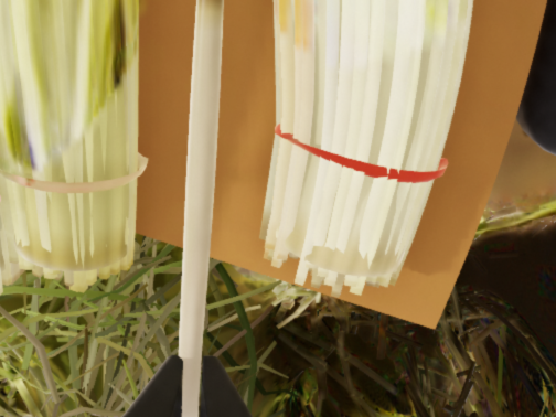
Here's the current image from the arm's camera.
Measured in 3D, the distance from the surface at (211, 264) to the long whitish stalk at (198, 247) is 29.5 cm.
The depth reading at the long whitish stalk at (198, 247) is 9.5 cm.
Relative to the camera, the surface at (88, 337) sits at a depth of 34.4 cm.
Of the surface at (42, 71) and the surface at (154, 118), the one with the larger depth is the surface at (154, 118).
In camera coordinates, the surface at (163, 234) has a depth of 22.4 cm.
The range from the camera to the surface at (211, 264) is 38.6 cm.
